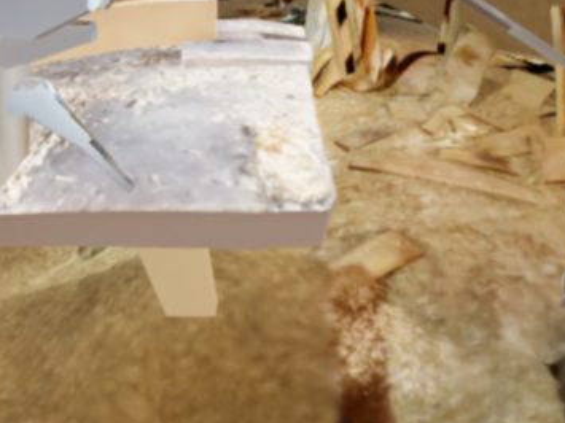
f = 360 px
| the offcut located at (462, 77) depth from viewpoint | 108.6 cm |
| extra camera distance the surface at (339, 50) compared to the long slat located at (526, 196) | 44.3 cm |
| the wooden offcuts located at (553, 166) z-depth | 81.5 cm |
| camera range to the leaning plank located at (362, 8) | 106.9 cm |
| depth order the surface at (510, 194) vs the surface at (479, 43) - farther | the surface at (479, 43) |
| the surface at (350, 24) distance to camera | 121.8 cm |
